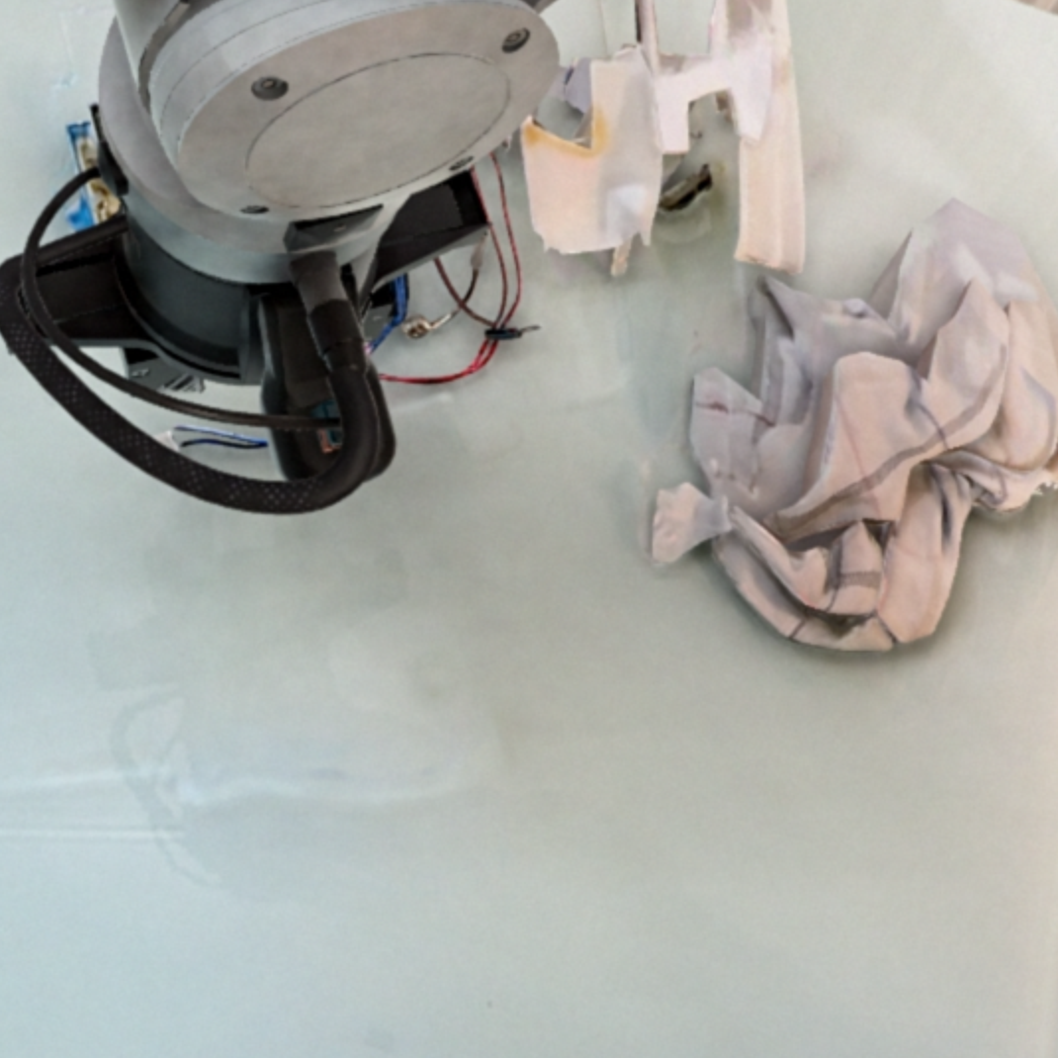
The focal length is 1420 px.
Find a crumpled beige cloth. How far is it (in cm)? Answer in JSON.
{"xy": [886, 467], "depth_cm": 52.2}
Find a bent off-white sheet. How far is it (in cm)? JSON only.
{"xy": [643, 109], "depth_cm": 57.3}
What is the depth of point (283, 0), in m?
0.231
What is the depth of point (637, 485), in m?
0.552
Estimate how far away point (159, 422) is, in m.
0.548
